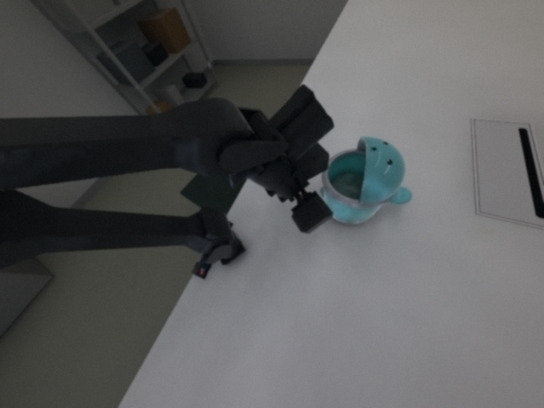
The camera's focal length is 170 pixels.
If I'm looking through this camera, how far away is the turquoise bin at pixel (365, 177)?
27.6 cm

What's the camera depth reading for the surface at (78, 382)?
101.5 cm

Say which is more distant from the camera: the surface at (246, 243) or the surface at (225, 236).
The surface at (246, 243)

